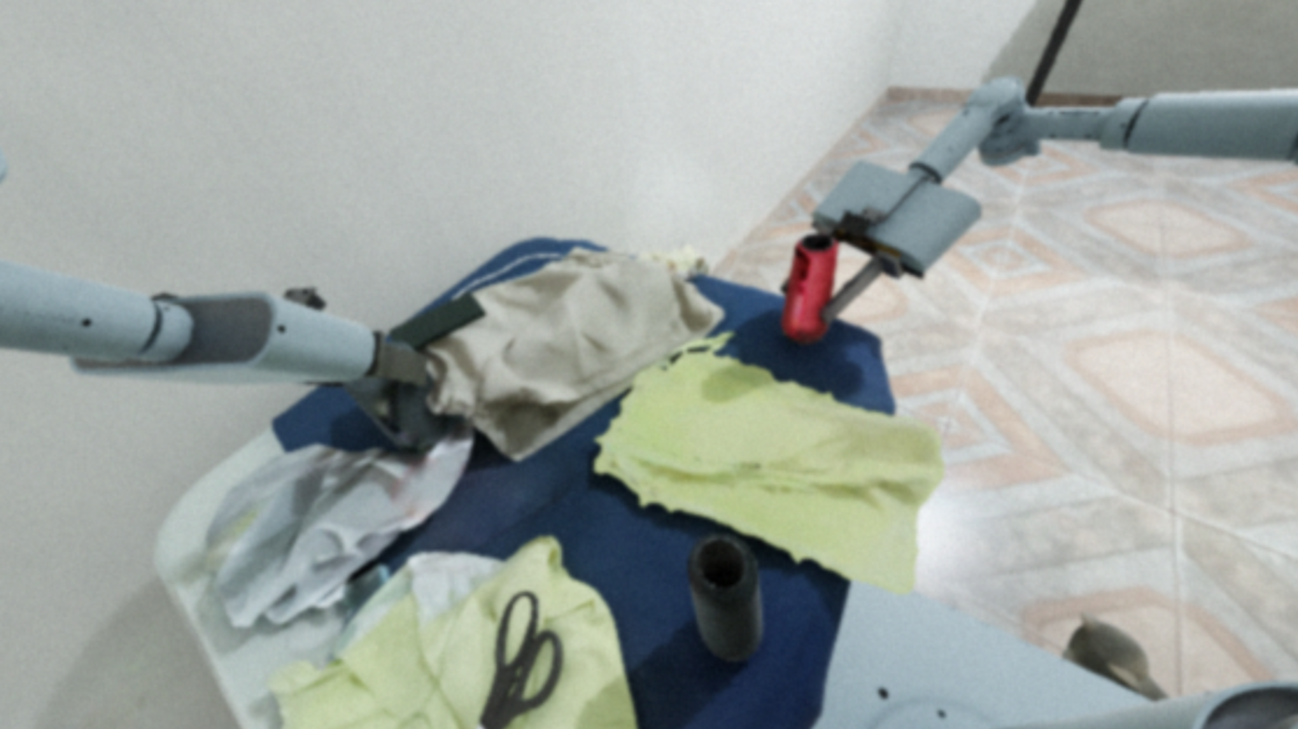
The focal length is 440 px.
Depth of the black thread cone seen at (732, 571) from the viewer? 0.339 metres
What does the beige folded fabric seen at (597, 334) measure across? 0.334 metres
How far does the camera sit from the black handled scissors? 0.324 metres
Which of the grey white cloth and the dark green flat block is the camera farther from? the dark green flat block
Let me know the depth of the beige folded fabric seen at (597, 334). 0.569 metres
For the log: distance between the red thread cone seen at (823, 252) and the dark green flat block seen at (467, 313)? 0.436 metres
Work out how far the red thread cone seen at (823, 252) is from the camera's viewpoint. 0.469 metres
